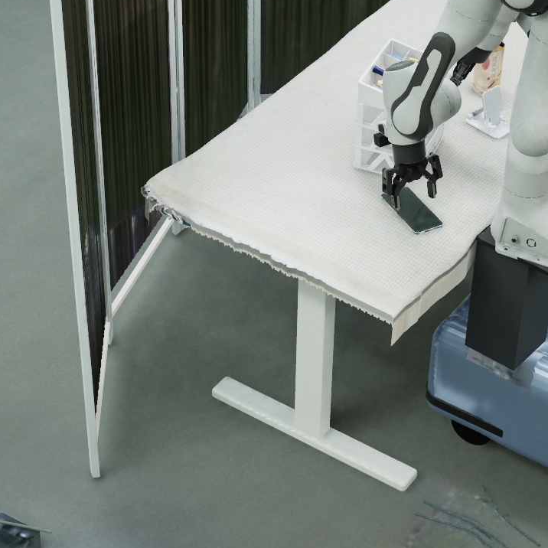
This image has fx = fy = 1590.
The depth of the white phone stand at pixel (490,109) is 388 cm.
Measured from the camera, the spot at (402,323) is 344 cm away.
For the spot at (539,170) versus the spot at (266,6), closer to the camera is the spot at (539,170).
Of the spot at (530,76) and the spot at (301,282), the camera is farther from the spot at (301,282).
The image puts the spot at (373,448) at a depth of 405 cm.
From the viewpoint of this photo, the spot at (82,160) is 368 cm away.
